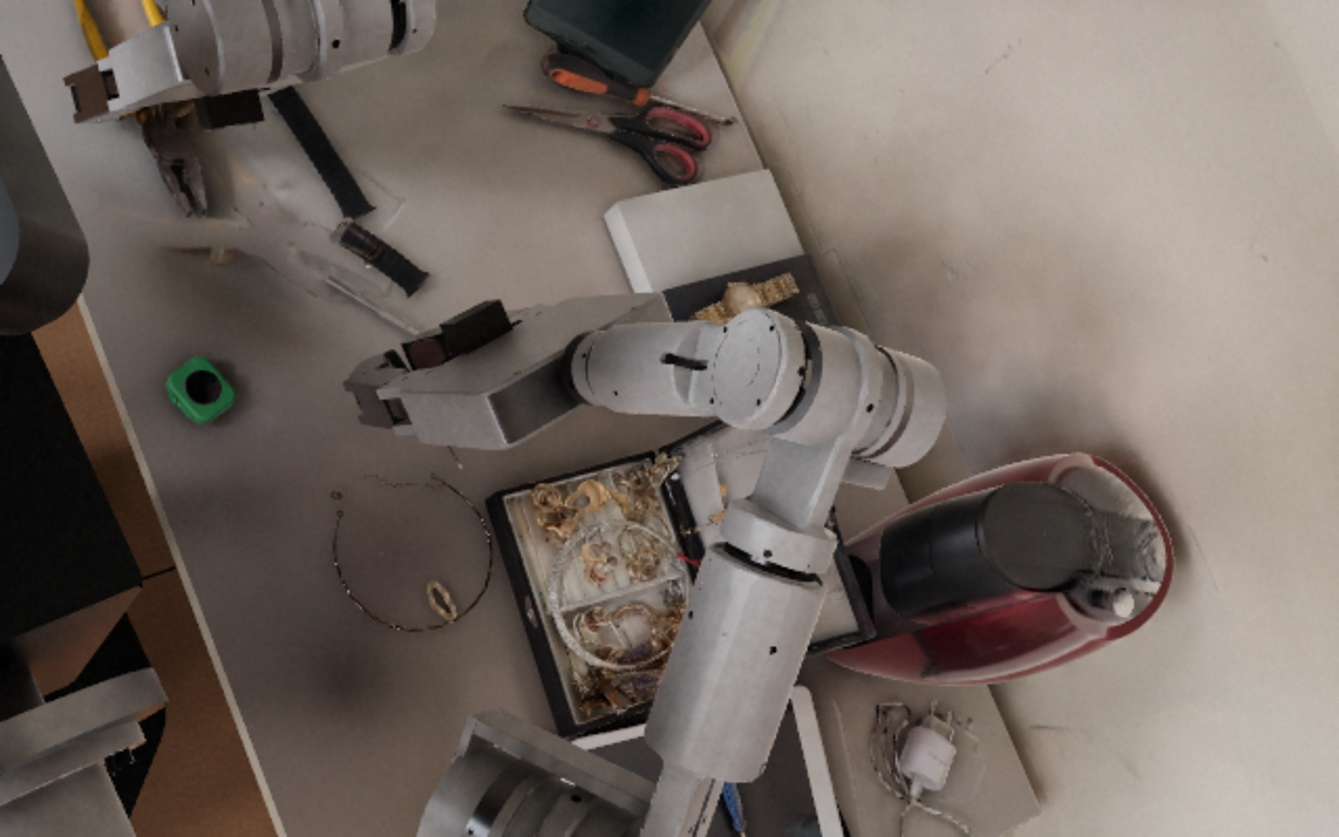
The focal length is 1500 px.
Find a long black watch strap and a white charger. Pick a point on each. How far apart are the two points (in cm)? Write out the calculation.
Long black watch strap: at (287, 103), depth ≈ 126.4 cm
White charger: at (919, 758), depth ≈ 132.7 cm
Difference in the image plane ≈ 78.3 cm
Depth difference = 132.7 - 126.4 = 6.3 cm
Straight-line distance = sqrt(difference in the image plane^2 + depth difference^2) = sqrt(78.3^2 + 6.3^2) = 78.6 cm
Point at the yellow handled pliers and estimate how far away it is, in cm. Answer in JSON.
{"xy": [157, 139], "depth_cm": 119.0}
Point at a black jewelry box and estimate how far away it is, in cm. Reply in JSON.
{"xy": [519, 557], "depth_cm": 121.3}
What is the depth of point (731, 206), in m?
1.403
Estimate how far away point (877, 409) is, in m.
0.830
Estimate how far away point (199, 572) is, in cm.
112.8
